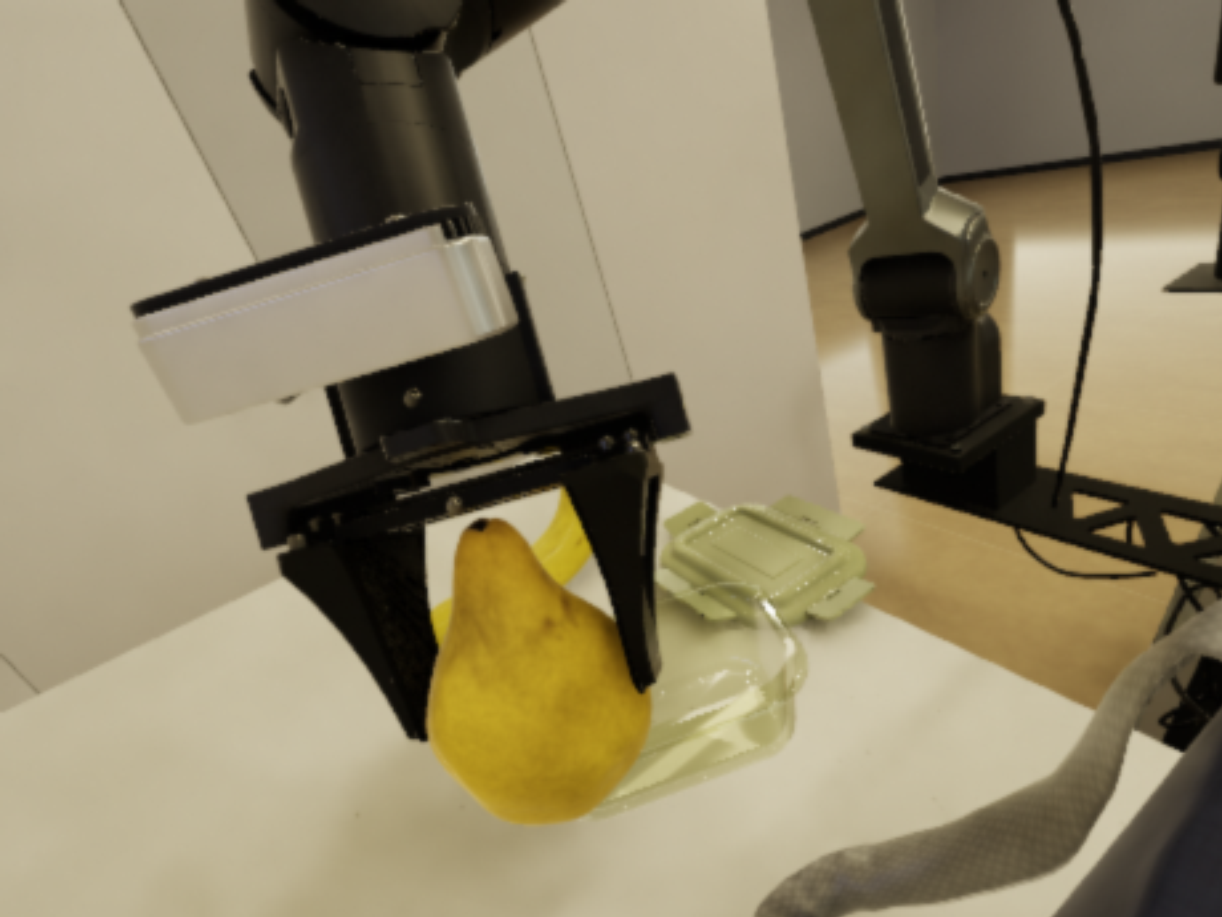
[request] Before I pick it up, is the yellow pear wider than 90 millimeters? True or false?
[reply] False.
